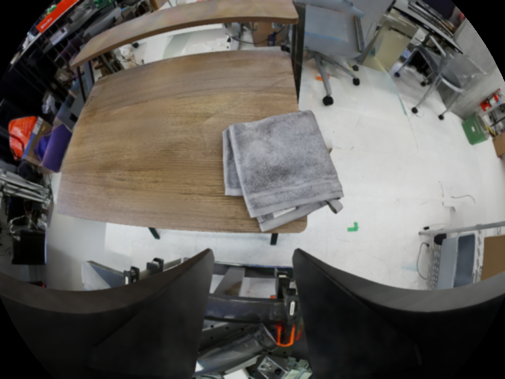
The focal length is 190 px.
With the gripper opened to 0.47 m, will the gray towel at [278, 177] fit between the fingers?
Yes
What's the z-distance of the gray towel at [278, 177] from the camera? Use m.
0.298 m
